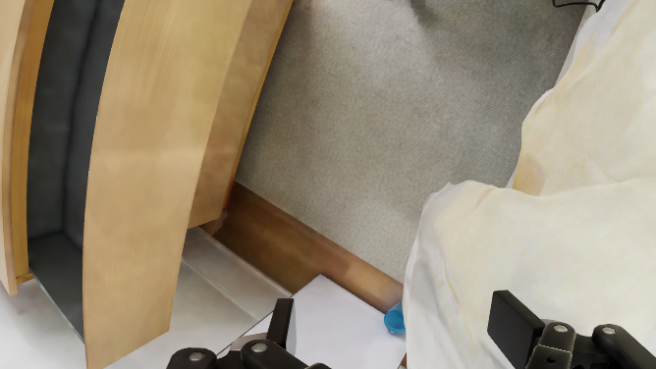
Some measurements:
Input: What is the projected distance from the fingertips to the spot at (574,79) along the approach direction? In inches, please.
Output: 5.3 in
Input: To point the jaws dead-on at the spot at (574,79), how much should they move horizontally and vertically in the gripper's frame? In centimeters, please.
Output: 19.1 cm to the right and 13.8 cm up
